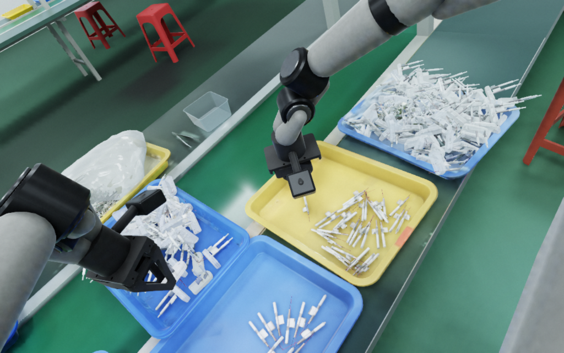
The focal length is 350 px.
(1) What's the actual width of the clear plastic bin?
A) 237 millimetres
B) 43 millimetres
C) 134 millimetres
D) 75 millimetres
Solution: C
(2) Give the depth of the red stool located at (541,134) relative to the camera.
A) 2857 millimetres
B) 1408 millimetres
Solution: B
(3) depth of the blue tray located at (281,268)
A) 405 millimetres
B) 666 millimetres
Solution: B
